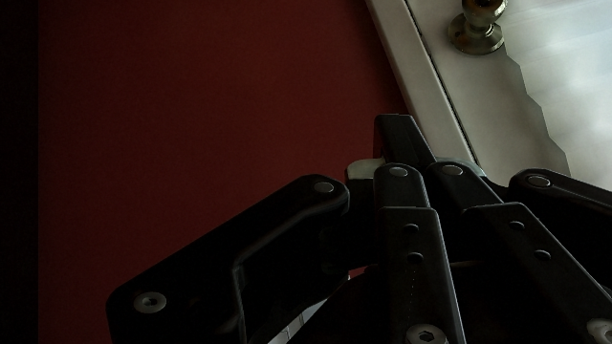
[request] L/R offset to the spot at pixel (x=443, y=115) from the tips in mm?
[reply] Close to 131 millimeters to the right.
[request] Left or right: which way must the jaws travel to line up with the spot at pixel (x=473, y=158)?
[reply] The spot at pixel (x=473, y=158)? right.
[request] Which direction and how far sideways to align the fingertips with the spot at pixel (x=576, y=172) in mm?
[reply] From here, 254 millimeters to the right.
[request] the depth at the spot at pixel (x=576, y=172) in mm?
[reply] Roughly 538 millimeters from the viewpoint.
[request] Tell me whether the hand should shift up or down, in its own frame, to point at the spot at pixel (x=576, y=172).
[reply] The gripper should go down.
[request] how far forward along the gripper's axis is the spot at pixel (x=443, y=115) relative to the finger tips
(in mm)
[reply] Something like 379 millimeters.
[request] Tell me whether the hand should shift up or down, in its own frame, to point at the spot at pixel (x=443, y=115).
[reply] It's down in the gripper's frame.
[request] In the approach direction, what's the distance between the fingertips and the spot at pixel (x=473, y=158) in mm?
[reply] 356 millimeters forward.
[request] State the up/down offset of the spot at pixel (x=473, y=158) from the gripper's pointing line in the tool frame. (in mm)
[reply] I'd say 182 millimeters down.
